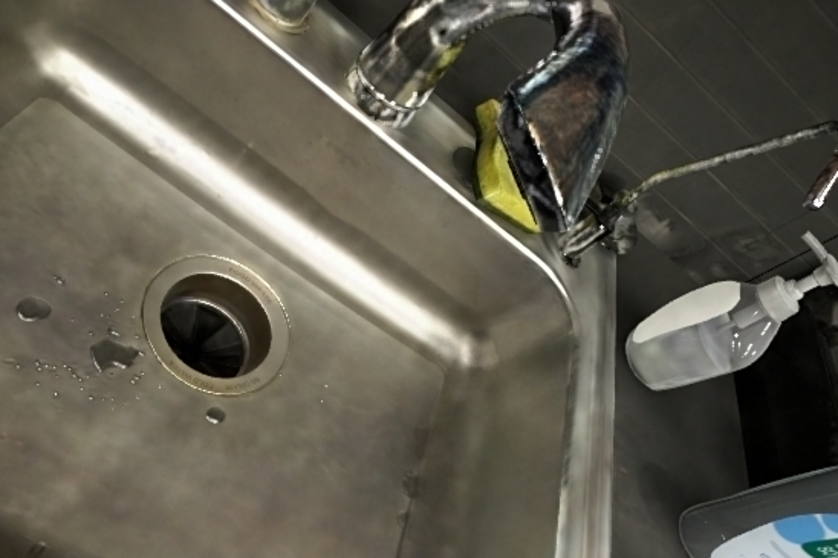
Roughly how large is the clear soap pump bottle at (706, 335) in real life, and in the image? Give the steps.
Real size ~ 11.2 cm
Endpoints: (633, 372), (763, 307)
Size in pixels = sqrt((763 - 633)**2 + (372 - 307)**2) = 145 px
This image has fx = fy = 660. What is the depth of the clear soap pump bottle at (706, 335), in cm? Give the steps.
Distance from the camera = focal length * real size / size in pixels = 660 * 11.2 / 145 = 51.0 cm
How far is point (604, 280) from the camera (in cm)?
59.6
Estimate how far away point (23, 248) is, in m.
0.431
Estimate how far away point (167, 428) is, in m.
0.434
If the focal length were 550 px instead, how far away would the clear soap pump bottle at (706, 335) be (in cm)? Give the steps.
Distance from the camera = focal length * real size / size in pixels = 550 * 11.2 / 145 = 42.5 cm
